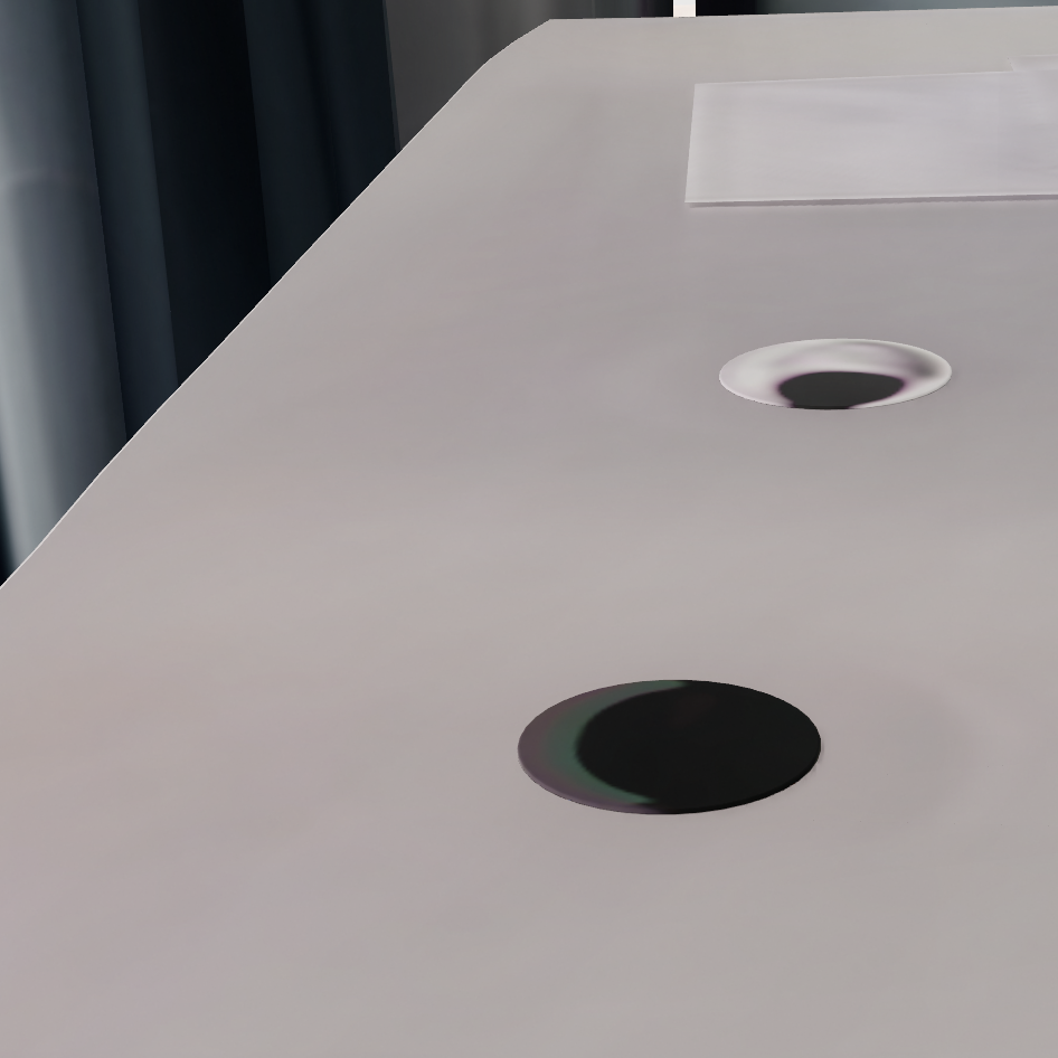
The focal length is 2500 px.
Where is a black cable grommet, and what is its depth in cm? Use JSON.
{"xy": [624, 724], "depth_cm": 40.6}
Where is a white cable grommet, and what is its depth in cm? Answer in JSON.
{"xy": [766, 381], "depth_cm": 57.2}
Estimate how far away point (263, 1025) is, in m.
0.329
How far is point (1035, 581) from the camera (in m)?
0.454
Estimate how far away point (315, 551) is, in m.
0.491
